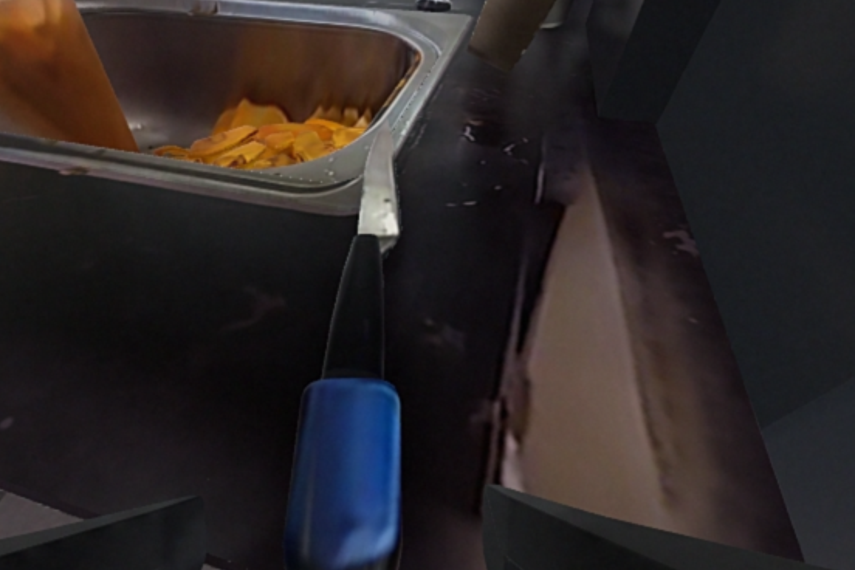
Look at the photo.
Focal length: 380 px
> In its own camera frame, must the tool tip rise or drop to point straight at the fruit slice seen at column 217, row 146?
Up.
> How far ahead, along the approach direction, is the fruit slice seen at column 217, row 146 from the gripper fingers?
9.9 in.
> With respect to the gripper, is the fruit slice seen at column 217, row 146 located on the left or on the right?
Left.
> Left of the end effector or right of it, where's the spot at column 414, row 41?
Right.
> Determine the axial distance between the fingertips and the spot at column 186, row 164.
5.3 in.
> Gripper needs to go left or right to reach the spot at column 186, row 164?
Left.
